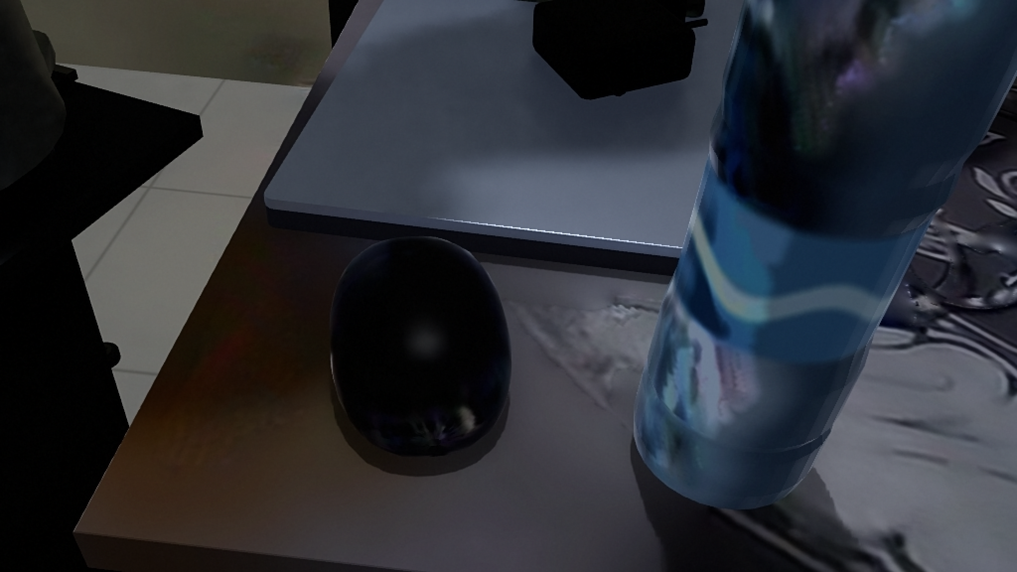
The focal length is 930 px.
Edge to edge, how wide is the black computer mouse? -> ~6.2 centimeters
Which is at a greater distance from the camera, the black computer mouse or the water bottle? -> the black computer mouse
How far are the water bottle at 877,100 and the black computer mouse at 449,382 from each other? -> ~15.8 centimeters
